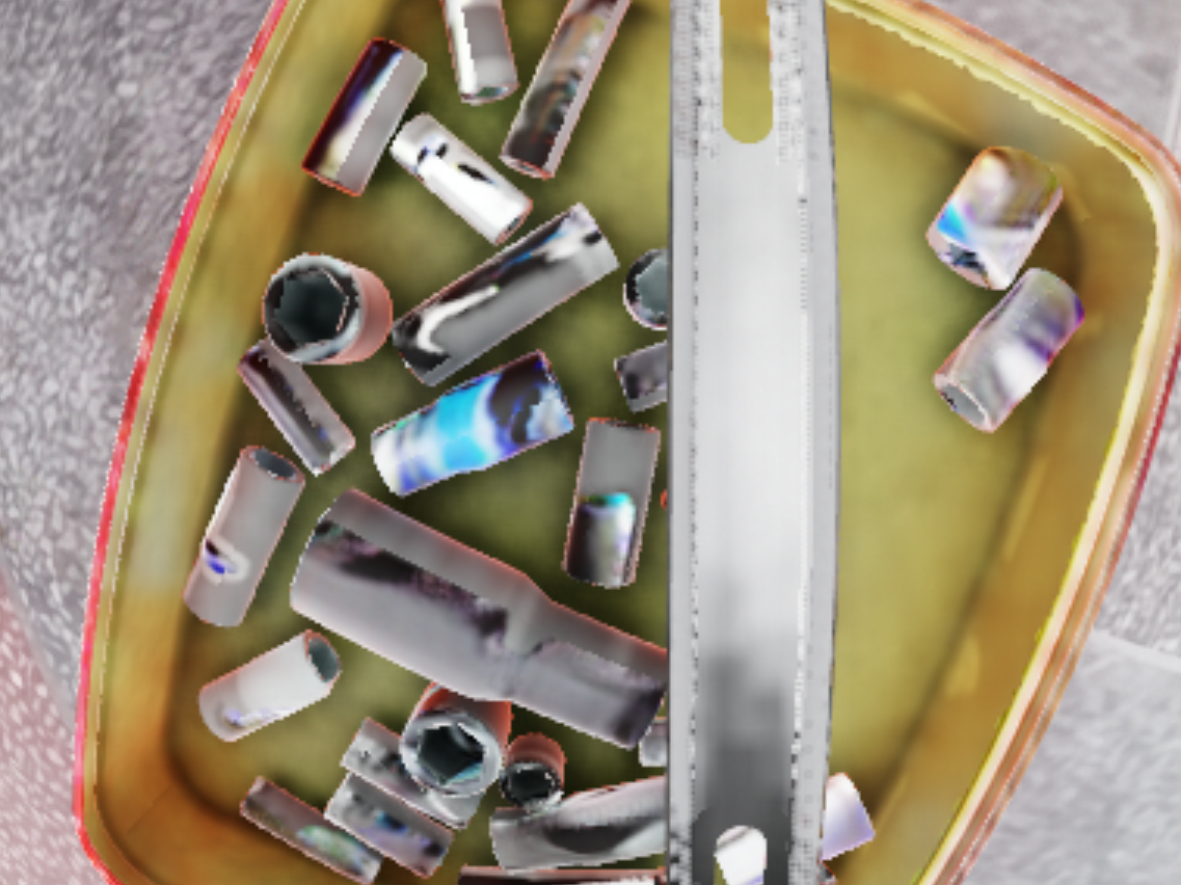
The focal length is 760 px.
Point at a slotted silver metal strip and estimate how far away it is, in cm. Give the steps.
Position in the image: (758, 238)
Edges: (666, 460), (840, 461)
Apparent span = √((840 - 666)² + (461 - 460)²) = 174 px
Physical span ≈ 2.2 cm
Depth = focal length · physical span / apparent span = 760 · 2.2 / 174 = 9.6 cm
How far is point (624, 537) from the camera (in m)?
0.179
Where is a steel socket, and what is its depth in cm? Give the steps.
Position in the image: (621, 493)
Edges: (595, 585), (625, 421)
Apparent span = √((625 - 595)² + (585 - 421)²) = 167 px
Physical span ≈ 4.1 cm
Depth = focal length · physical span / apparent span = 760 · 4.1 / 167 = 18.7 cm
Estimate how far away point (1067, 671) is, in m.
0.151
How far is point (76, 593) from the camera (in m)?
0.185
